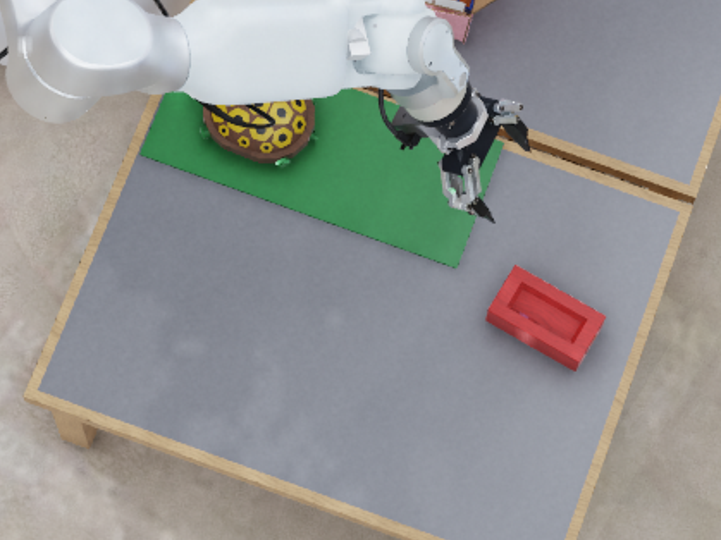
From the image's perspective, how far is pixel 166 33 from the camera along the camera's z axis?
254.5 cm

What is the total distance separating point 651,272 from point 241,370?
0.471 meters

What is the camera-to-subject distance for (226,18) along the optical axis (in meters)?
2.576

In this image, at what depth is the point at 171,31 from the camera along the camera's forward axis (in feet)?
8.376

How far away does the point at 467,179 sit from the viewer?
2849 mm

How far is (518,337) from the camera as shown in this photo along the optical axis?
3024 millimetres

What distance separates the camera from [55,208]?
3317 mm

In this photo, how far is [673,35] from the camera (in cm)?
314.3

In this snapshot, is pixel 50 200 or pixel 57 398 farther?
pixel 50 200

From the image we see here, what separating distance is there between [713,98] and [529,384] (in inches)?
15.85

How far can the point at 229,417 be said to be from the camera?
9.838ft

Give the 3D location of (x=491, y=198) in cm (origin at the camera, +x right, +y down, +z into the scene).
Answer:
(14.7, -8.0, 308.0)

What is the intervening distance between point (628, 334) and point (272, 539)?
497 mm

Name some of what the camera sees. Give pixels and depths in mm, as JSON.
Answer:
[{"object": "red rectangular block", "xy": [532, 315], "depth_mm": 3004}, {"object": "wide table", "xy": [308, 331], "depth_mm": 3029}]

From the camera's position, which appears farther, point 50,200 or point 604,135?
point 50,200

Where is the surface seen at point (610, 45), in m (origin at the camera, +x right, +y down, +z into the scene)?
(0.287, -0.258, 3.138)

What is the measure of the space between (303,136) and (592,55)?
35.0 centimetres
